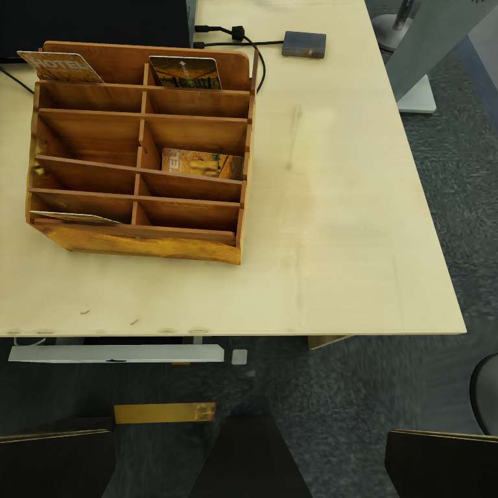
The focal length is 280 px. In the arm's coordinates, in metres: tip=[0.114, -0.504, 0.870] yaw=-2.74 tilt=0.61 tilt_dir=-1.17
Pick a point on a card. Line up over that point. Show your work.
Card: at (166, 66)
Spot straight below the gripper: (249, 377)
Error right in the image ~ -0.069 m
Error up in the image ~ 0.251 m
Image right, in the arm's axes = (cos(yaw), sin(yaw)) = (cos(-2.74), sin(-2.74)) = (-0.920, -0.391)
Image up, in the arm's axes = (-sin(yaw), cos(yaw)) = (0.391, -0.920)
Move = error right * image right + error up * image up = -0.069 * (-0.920, -0.391) + 0.251 * (0.391, -0.920) = (0.162, -0.204) m
Target = tip + move = (0.114, -0.504) + (0.162, -0.204) = (0.276, -0.708) m
Length of the move = sqrt(0.162**2 + (-0.204)**2) = 0.260 m
Lined up before the move (within 0.02 m)? 0.260 >= 0.02, so no
